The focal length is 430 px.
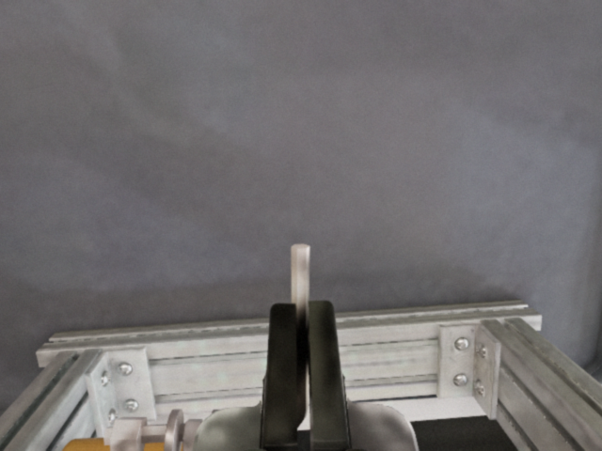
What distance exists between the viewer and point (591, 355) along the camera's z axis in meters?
0.470

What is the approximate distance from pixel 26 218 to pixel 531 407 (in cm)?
45.7

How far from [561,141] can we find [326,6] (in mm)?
253

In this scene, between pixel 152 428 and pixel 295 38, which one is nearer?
pixel 152 428

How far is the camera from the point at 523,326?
0.392 m

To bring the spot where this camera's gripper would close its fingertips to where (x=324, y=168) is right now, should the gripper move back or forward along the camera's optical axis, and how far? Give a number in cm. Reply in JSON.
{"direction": "forward", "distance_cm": 29.0}

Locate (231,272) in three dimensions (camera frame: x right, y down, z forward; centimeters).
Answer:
(-6.9, 4.6, 42.6)

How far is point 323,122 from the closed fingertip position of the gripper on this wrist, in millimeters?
306

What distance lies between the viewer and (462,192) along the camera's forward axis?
16.28 inches

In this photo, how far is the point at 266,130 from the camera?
0.393m

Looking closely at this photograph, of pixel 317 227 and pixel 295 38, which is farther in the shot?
pixel 317 227

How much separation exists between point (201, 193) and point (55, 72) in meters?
0.160

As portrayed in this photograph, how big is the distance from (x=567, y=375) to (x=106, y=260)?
40.2 centimetres

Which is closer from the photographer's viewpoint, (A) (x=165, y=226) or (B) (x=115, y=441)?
(B) (x=115, y=441)

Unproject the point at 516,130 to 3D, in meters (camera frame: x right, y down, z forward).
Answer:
(0.202, -0.089, 0.406)

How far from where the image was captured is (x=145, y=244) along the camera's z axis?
411 millimetres

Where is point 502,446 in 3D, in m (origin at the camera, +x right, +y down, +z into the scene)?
(0.626, 0.687, 1.343)

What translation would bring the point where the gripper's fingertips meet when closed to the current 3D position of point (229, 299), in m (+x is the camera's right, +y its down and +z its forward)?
(-0.072, 0.047, 0.319)

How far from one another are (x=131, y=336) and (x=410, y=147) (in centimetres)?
32.7

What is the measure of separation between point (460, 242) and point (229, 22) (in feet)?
0.973

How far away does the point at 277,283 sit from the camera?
43.1 cm

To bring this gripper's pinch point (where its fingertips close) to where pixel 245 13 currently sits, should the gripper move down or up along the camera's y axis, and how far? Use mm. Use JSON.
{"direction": "up", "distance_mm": 209}

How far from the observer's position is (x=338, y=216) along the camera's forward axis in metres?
0.414

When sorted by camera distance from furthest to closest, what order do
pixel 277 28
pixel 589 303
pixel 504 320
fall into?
pixel 589 303 > pixel 504 320 > pixel 277 28

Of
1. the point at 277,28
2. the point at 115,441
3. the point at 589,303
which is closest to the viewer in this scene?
the point at 115,441

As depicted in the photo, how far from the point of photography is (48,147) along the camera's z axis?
0.382m

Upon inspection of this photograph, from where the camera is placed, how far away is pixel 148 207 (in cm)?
40.4
